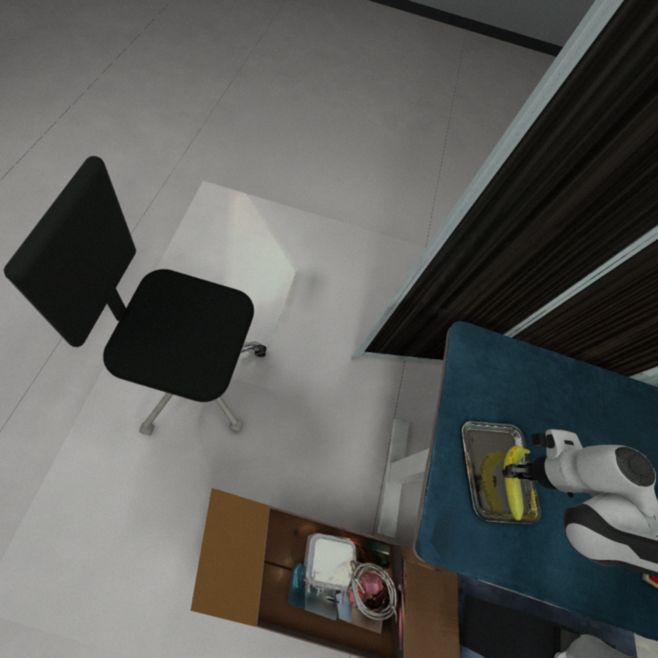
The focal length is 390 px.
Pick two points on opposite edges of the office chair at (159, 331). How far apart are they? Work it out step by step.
Physical size ≈ 72.6 cm
Opposite edges: (39, 220), (224, 392)
Apparent size = sqrt((224 - 39)^2 + (392 - 220)^2) = 253 px
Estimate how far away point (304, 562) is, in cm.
132.9
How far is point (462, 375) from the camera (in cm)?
120.5
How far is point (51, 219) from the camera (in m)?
0.958
